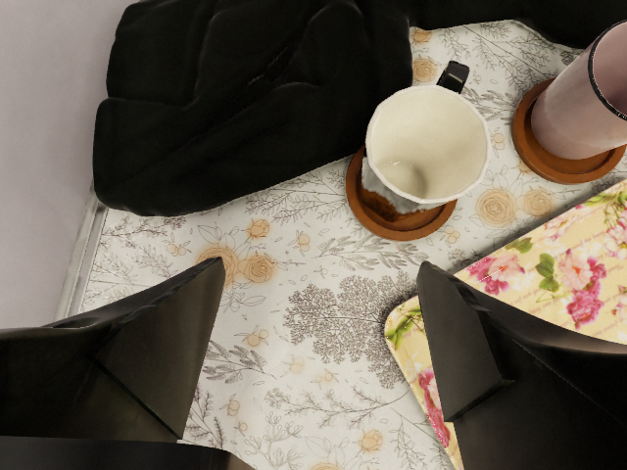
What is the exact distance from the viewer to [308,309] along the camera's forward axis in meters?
0.34

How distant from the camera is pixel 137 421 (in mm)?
91

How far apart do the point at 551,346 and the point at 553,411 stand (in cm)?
1.2

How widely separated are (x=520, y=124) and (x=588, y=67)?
84 millimetres

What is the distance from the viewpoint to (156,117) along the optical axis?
321 millimetres

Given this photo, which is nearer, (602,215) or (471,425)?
(471,425)

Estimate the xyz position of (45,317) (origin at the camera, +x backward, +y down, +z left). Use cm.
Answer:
(-37.9, 8.7, 28.1)

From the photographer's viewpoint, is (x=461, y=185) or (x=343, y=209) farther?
(x=343, y=209)

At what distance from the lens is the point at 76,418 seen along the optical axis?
0.225 ft

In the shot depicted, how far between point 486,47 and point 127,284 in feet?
1.43

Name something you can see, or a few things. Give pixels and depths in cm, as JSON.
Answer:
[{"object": "brown coaster", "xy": [590, 168], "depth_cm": 34.5}, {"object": "mauve mug", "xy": [609, 100], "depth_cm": 34.1}]

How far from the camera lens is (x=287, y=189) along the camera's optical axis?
35.5 cm

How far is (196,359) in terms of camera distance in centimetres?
12.6

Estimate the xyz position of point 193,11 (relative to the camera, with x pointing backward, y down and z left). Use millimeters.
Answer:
(-340, -213, 114)

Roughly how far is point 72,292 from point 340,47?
377 millimetres

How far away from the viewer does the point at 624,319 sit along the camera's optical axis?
12.87 inches

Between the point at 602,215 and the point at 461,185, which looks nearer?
the point at 461,185

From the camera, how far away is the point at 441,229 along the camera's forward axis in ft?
1.13
